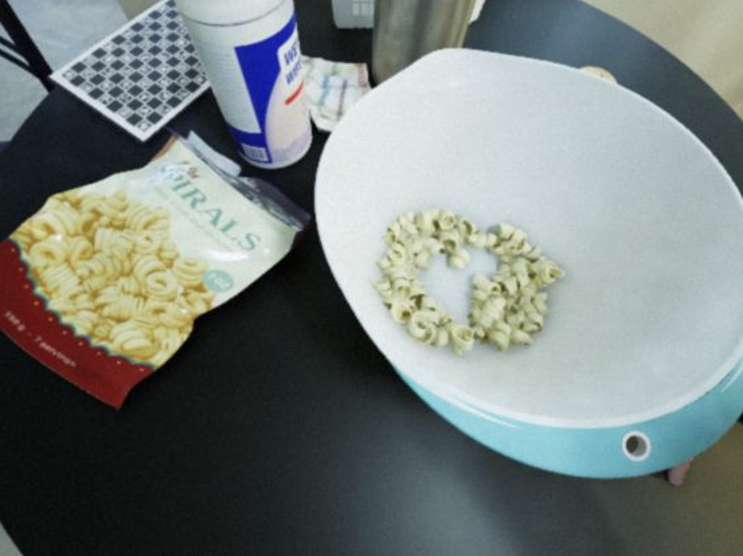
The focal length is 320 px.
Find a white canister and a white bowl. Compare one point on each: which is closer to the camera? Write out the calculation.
White canister: pixel (269, 73), depth ≈ 32.5 cm
White bowl: pixel (567, 399), depth ≈ 19.8 cm
Compare the depths: 19.8 < 32.5
Closer to the camera: white bowl
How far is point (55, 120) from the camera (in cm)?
50.0
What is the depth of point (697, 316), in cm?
20.7
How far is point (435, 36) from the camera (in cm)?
40.4
